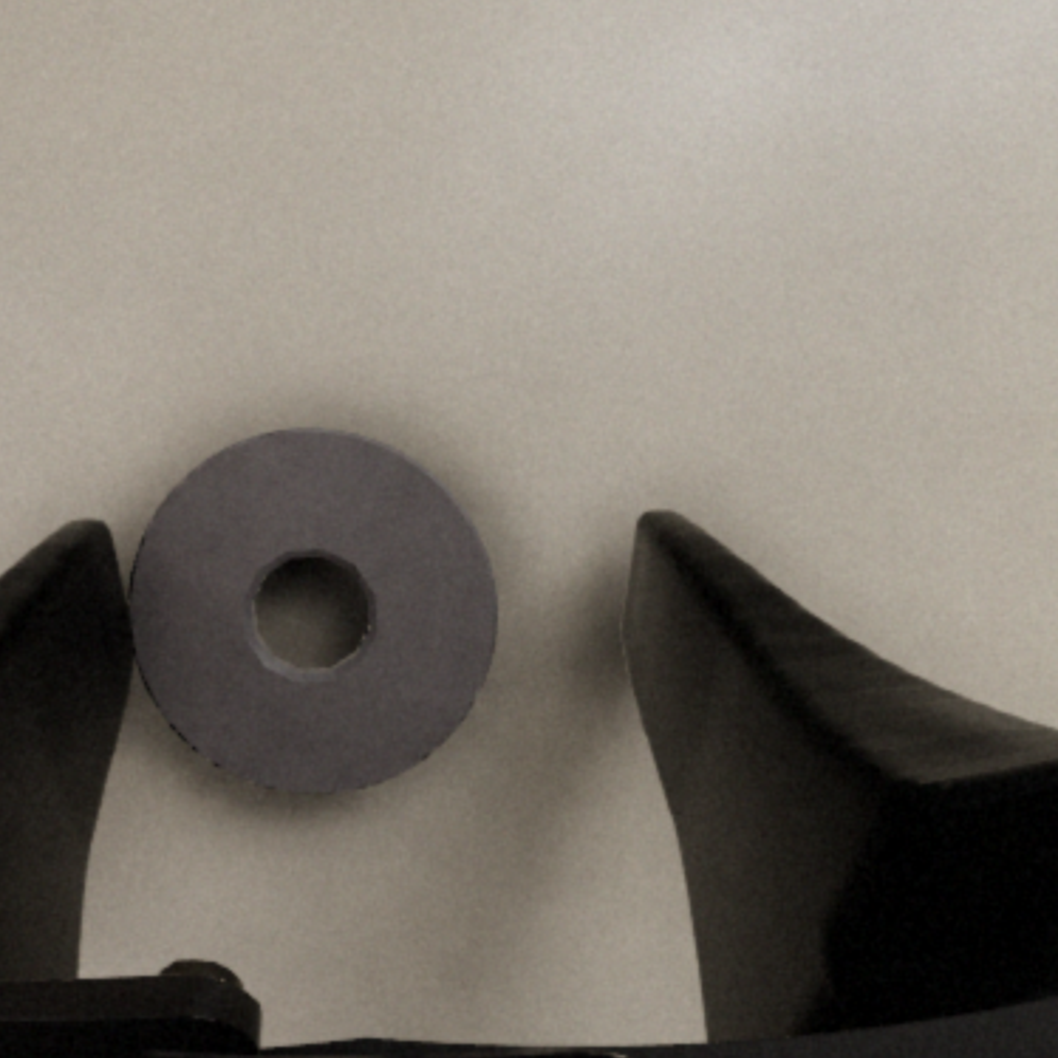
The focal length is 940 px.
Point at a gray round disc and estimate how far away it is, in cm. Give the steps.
Pixel: (411, 541)
Endpoints: (181, 479), (443, 742)
Size in the image = √((443 − 181)² + (742 − 479)²) = 371 px
True size ≈ 4.7 cm
Depth = focal length × true size ÷ size in the image = 940 × 4.7 ÷ 371 = 11.9 cm
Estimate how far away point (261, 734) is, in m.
0.114
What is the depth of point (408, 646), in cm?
11.5
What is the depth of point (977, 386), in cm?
13.1
